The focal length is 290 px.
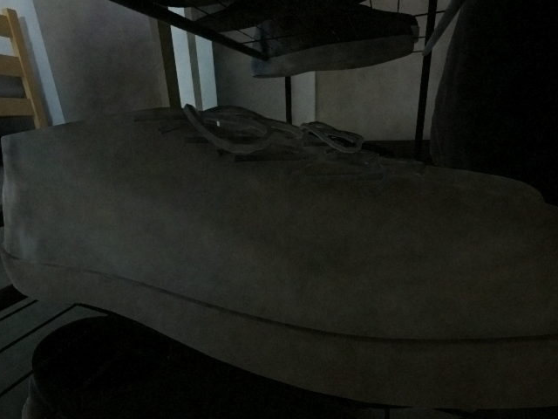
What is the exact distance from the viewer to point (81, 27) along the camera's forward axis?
1392 millimetres

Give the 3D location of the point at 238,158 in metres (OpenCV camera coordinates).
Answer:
(-0.015, -0.018, 0.103)

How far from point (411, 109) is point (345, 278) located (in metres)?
1.223

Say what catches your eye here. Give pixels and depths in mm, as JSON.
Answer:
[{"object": "shoe rack", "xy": [207, 34], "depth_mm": 345}, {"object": "grey sneaker", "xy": [274, 273], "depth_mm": 82}]

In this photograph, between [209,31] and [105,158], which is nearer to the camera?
[105,158]

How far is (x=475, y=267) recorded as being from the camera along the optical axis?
7.2 centimetres

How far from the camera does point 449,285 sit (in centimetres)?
7.2

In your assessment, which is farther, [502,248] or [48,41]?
[48,41]

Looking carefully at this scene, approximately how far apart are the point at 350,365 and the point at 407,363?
1.5 centimetres

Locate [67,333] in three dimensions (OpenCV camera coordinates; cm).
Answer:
(-16.3, 9.5, 21.6)

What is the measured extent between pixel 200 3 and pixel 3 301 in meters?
0.307

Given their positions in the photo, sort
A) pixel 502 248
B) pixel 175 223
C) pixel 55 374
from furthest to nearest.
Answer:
pixel 55 374 > pixel 175 223 > pixel 502 248

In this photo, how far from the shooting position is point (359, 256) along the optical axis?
0.077 m

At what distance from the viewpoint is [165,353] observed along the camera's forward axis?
0.218 m

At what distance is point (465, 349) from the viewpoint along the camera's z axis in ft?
0.236

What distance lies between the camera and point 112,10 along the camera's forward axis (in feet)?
4.139

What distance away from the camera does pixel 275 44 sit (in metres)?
0.508
